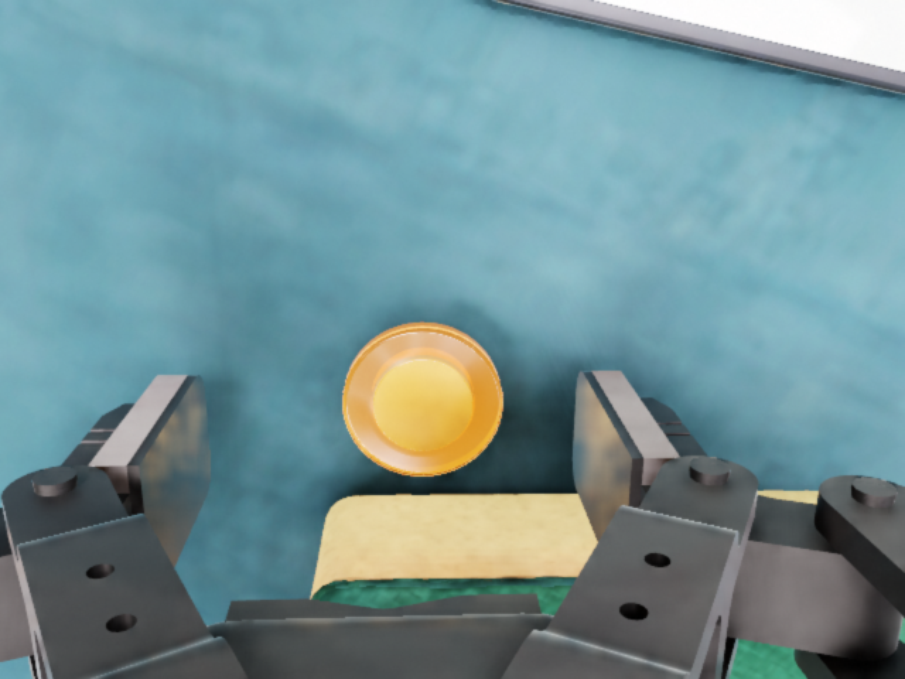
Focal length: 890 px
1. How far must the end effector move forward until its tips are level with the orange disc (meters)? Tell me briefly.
About 0.006m, forward only.
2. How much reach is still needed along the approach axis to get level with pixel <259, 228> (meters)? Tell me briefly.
0.012m forward.
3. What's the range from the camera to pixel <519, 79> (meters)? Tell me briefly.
0.149m or so.
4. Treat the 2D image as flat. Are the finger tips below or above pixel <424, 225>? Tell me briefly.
The finger tips appear below pixel <424, 225> in the 2D image.
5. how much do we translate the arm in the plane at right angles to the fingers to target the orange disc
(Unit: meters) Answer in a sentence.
0.005m to the right and 0.006m up should do it.
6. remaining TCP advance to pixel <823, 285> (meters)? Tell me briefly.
Approx. 0.011m.
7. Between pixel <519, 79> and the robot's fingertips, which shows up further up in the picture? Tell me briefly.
Pixel <519, 79> is further up in the picture.
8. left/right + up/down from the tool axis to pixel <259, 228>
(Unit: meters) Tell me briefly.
About 0.023m to the left and 0.033m up.
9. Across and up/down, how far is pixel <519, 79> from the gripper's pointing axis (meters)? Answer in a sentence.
To line the gripper up with pixel <519, 79> in its own frame, it should move 0.022m to the right and 0.058m up.
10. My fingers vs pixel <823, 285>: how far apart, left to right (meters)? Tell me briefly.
Around 0.079m to the right.
